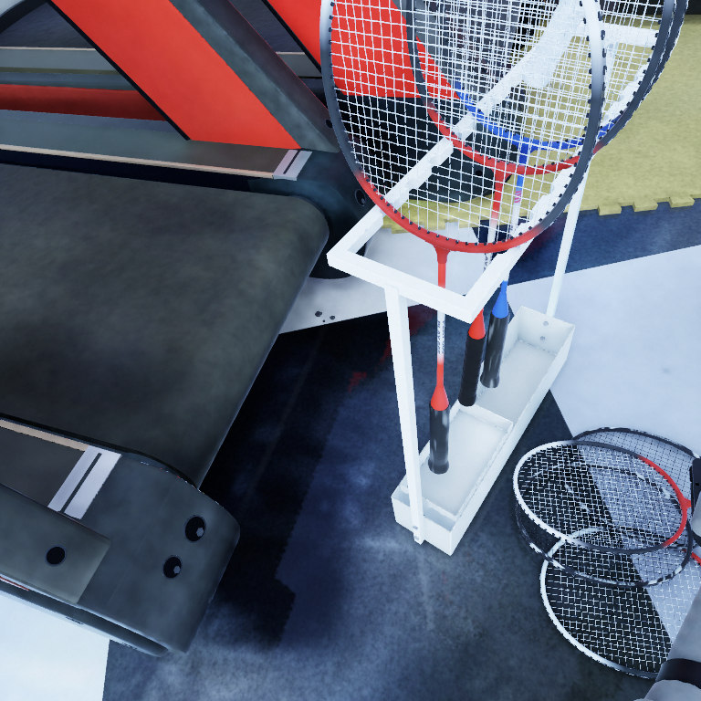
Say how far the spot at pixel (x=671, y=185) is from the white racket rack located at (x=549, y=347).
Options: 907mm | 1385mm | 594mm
594mm
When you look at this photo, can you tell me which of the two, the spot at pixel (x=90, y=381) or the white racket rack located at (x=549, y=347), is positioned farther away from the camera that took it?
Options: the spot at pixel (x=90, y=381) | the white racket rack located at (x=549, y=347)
the white racket rack located at (x=549, y=347)
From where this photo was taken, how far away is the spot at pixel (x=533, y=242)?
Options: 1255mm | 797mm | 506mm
1255mm
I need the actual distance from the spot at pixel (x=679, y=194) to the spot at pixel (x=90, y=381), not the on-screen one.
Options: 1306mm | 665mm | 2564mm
1306mm
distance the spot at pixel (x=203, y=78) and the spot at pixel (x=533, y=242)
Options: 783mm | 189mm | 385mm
783mm
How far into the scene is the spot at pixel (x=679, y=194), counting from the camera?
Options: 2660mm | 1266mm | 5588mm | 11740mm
1266mm
